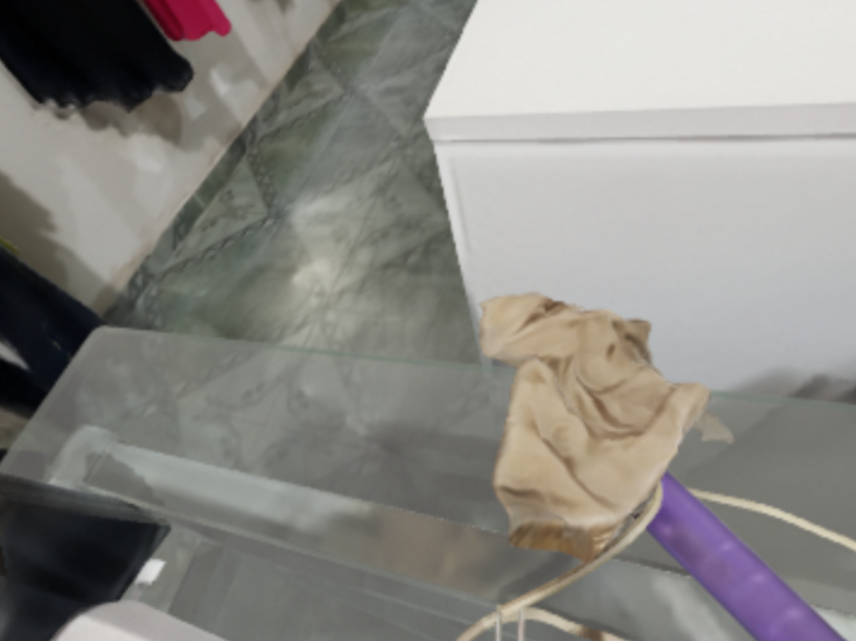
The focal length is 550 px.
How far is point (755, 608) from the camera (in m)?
0.175
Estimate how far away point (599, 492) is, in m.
0.194
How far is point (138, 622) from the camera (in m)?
0.212
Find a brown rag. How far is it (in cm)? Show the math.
Pixel: (577, 471)
Endpoints: (590, 311), (610, 539)
Size in pixels = √((610 - 590)² + (539 - 311)²) = 229 px
Actual size ≈ 8.8 cm
Distance from the camera = focal length × actual size / size in pixels = 550 × 8.8 / 229 = 21.1 cm
